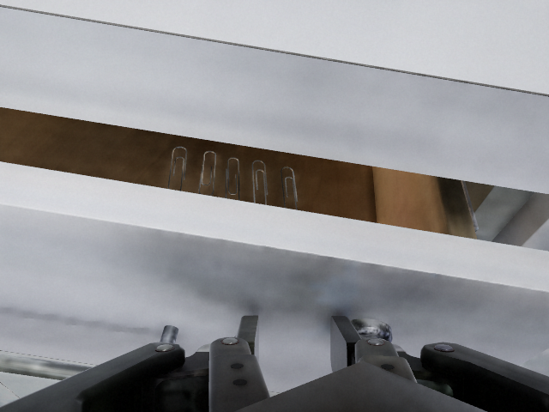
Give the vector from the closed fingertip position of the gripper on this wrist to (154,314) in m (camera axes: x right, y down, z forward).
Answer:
(-0.062, -0.007, 0.016)

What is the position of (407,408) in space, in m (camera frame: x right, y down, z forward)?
(0.010, 0.015, 0.030)

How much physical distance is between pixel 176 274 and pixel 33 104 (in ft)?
0.253

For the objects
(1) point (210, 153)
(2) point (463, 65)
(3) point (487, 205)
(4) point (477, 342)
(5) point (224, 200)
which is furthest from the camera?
(1) point (210, 153)

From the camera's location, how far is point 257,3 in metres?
0.133

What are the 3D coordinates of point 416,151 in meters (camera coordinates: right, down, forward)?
(0.048, -0.018, 0.136)

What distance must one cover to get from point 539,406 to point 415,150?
0.260 feet

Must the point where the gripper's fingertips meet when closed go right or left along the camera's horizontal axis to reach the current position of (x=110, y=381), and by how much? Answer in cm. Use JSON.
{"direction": "left", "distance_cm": 4.7}

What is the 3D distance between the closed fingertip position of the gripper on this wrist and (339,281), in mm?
39

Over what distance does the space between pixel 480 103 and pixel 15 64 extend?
14.4 cm

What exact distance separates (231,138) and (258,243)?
3.8 centimetres

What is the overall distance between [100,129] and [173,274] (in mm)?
210

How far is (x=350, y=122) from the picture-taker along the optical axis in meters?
0.130

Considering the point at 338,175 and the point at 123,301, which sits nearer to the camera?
the point at 123,301

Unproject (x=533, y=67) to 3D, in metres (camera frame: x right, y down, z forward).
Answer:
(0.081, -0.043, 0.126)

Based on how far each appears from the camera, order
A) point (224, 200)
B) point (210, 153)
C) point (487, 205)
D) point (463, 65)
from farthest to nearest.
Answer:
point (210, 153) > point (487, 205) > point (224, 200) > point (463, 65)

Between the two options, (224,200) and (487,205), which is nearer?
(224,200)

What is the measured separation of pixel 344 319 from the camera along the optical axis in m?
0.157

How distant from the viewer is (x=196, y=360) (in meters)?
0.120

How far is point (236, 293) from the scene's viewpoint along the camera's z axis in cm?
15.9

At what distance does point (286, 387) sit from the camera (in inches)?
9.39

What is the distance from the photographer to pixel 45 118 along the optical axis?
1.040 feet

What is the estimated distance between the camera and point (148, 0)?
4.94 inches

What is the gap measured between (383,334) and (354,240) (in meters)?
0.048

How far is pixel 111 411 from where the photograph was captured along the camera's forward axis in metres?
0.093

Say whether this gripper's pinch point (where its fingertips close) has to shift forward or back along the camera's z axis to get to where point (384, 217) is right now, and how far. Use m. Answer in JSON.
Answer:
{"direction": "forward", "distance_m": 0.108}
